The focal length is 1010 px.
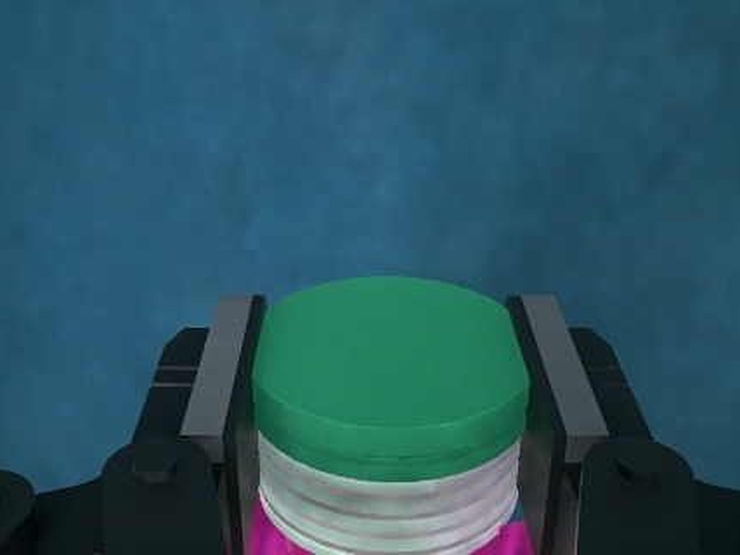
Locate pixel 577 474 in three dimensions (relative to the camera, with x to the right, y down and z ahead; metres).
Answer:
(0.025, 0.023, 0.119)

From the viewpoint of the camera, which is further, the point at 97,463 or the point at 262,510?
the point at 97,463

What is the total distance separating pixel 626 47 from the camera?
0.255 meters

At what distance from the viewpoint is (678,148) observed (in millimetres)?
261

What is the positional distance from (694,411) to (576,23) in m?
0.112

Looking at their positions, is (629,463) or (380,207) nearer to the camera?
(629,463)

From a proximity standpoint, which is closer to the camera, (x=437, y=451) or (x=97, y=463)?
(x=437, y=451)

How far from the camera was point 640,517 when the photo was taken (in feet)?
0.344

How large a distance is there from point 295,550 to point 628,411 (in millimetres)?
54

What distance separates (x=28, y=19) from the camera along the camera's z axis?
25.6 centimetres

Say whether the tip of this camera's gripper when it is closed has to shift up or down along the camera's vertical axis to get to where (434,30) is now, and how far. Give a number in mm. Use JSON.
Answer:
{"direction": "up", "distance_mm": 76}

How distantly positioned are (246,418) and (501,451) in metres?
0.034

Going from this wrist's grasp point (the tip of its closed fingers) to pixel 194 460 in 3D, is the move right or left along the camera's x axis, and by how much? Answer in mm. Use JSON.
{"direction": "left", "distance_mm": 22}

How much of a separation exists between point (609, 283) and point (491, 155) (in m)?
0.048

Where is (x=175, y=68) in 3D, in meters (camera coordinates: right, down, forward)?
(-0.050, -0.054, 0.259)

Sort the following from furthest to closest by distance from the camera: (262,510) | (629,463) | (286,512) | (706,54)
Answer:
(706,54), (262,510), (286,512), (629,463)

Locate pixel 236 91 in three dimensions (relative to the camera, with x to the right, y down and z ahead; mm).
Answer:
(-35, -48, 260)

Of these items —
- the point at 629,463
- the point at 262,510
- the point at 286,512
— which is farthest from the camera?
the point at 262,510

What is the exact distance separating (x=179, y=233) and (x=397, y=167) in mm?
62

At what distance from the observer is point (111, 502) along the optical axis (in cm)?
10.6

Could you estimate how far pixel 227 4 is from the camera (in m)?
0.254

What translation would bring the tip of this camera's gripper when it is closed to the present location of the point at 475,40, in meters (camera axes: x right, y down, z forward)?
(0.024, -0.073, 0.104)

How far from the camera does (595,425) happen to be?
12.1cm

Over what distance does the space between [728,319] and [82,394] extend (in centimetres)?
18.1

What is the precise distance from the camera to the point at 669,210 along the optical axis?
0.873 feet

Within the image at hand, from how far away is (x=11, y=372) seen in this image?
284mm

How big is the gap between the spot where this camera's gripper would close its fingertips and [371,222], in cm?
12.1
